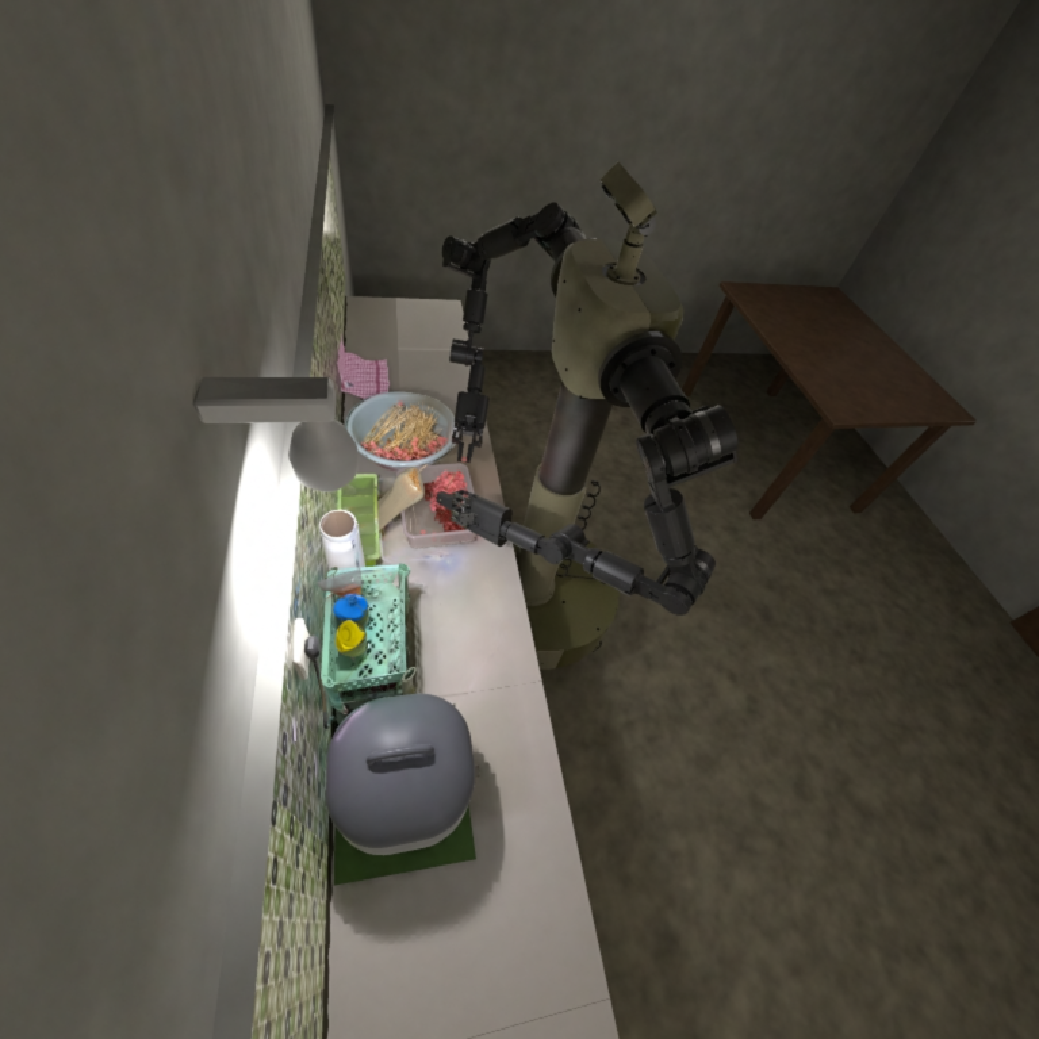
| the gray rice cooker located at (428, 766) real width | 27 centimetres |
| depth of the pink checked cloth located at (370, 374) | 197 centimetres |
| estimated depth of the white paper towel roll located at (334, 525) | 122 centimetres |
